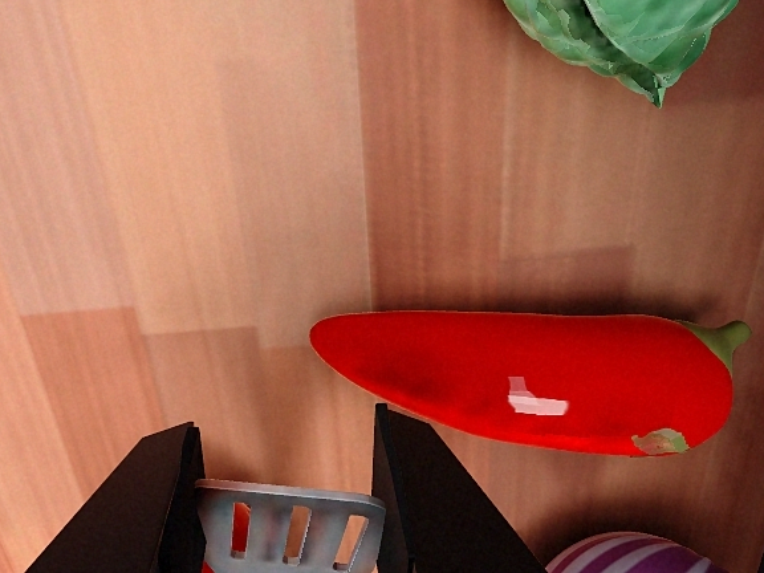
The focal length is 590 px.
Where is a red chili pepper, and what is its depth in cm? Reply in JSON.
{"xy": [604, 395], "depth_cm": 11.8}
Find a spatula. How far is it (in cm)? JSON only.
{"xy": [272, 517], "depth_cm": 9.3}
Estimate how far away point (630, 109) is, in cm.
12.2
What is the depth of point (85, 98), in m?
0.124
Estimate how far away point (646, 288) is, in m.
0.139
